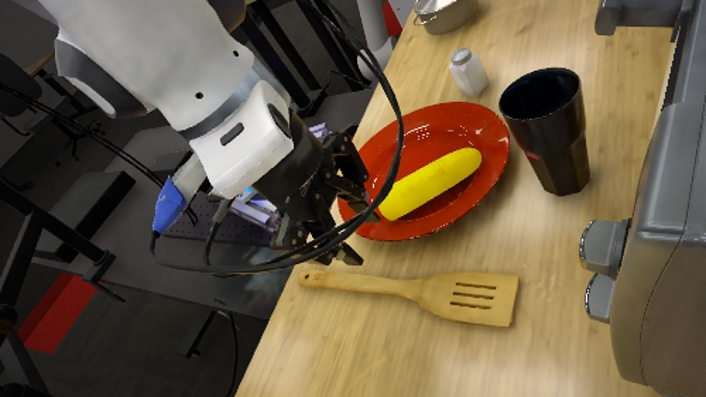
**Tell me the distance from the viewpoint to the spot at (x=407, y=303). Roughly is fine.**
54 centimeters.

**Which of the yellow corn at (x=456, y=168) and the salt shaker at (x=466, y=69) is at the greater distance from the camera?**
The salt shaker.

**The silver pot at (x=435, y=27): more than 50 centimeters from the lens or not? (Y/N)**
Y.

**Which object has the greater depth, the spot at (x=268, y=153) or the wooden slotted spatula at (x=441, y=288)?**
The wooden slotted spatula at (x=441, y=288).

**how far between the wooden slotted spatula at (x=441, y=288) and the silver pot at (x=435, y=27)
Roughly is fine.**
57 centimeters.

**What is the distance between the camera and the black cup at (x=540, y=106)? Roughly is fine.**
51 centimeters.

